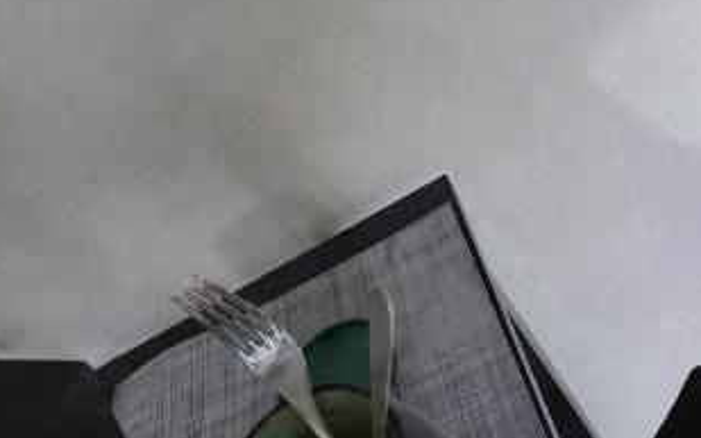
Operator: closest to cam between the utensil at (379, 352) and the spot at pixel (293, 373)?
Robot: The utensil at (379, 352).
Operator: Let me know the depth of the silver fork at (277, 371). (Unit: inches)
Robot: 10.3 inches.
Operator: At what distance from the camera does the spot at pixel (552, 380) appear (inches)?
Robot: 22.7 inches.
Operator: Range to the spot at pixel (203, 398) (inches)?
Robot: 18.7 inches.
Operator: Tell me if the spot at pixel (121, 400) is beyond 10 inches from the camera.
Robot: Yep.
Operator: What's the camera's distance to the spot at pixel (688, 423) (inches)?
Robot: 2.0 inches.
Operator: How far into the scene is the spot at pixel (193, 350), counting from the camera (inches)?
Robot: 20.3 inches.
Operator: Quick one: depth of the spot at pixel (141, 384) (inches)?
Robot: 20.6 inches.
